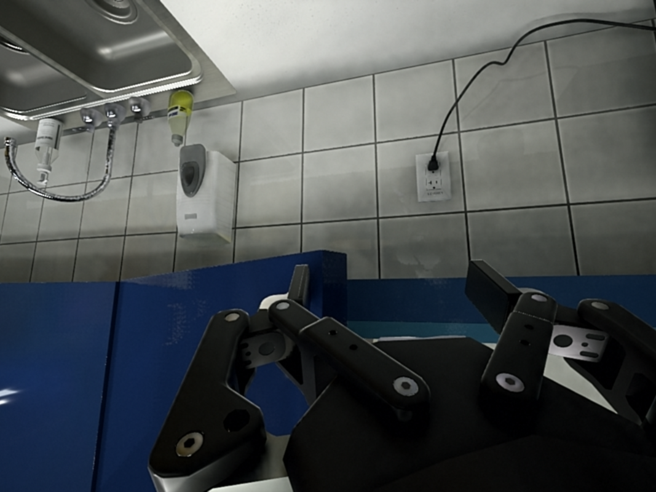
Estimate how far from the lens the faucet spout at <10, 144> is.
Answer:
Roughly 0.756 m.
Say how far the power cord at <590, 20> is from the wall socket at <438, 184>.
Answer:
Roughly 0.437 m.
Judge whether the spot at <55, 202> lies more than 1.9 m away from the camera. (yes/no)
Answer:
No.
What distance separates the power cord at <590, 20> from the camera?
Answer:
Roughly 0.595 m.
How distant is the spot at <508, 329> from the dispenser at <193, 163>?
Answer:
Roughly 0.829 m.
